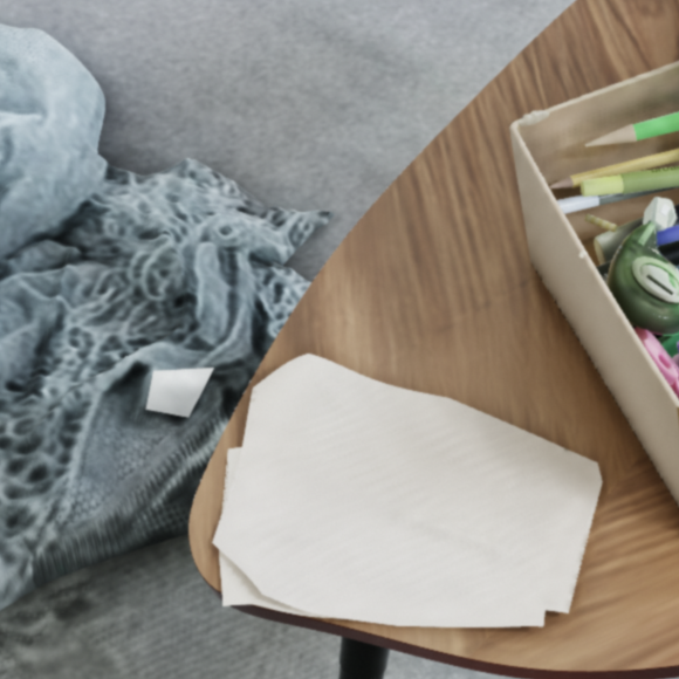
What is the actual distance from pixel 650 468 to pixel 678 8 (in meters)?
0.324

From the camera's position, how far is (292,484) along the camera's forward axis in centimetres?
153.7

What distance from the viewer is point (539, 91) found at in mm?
1694

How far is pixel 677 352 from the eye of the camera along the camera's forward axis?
59.44 inches

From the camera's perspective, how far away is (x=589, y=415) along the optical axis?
1544 mm

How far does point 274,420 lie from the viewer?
1.559m

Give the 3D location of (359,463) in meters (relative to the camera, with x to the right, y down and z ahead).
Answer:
(0.010, 0.061, 1.540)

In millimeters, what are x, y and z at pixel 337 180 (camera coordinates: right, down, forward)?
(-1, -115, 2261)

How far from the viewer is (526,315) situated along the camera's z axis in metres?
1.591

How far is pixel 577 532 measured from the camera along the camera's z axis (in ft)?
4.904

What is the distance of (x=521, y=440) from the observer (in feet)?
5.038
